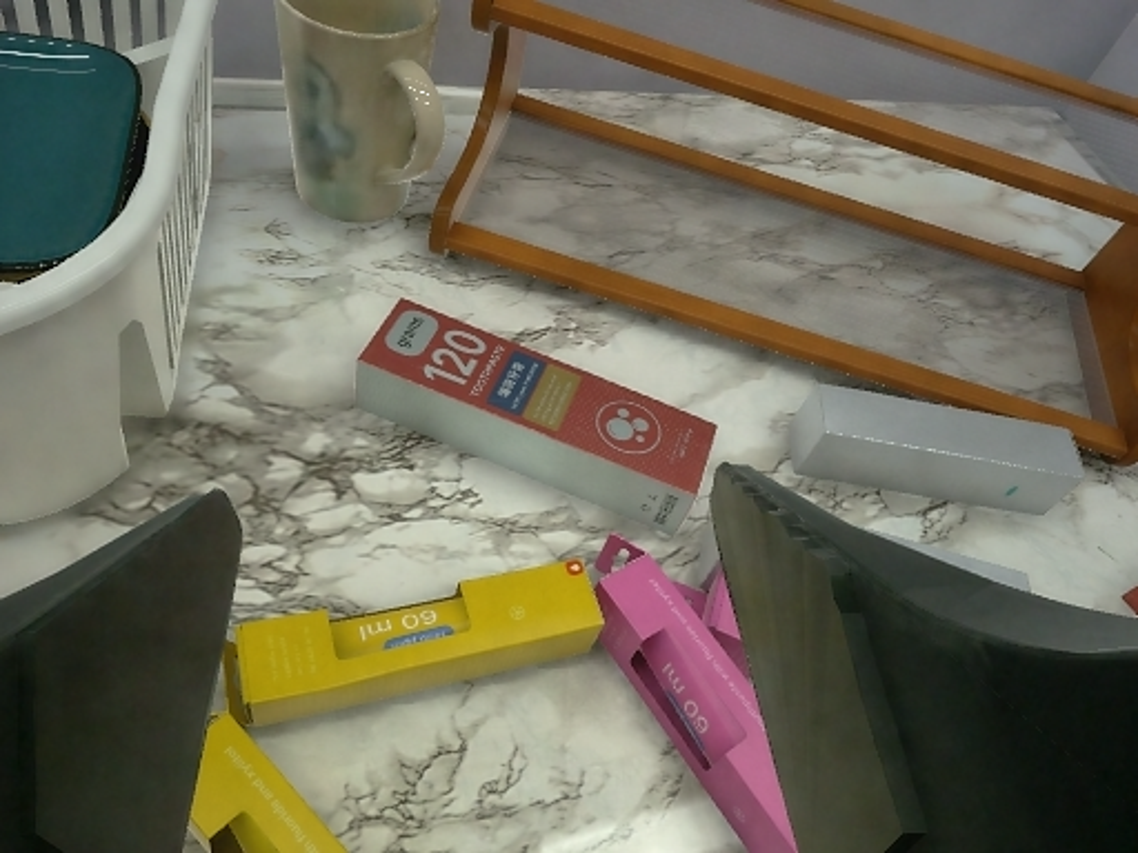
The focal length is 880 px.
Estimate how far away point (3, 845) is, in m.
0.085
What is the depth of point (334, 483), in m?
0.468
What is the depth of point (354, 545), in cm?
44.9
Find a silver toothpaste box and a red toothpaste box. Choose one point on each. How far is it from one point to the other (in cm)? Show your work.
Silver toothpaste box: at (934, 447), depth ≈ 51.7 cm
Red toothpaste box: at (654, 452), depth ≈ 47.3 cm
Difference in the image plane ≈ 16.9 cm
Depth difference = 51.7 − 47.3 = 4.4 cm
Distance = √(difference in the image plane² + depth difference²) = √(16.9² + 4.4²) = 17.5 cm
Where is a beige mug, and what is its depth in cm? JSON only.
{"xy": [381, 87], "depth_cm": 50.9}
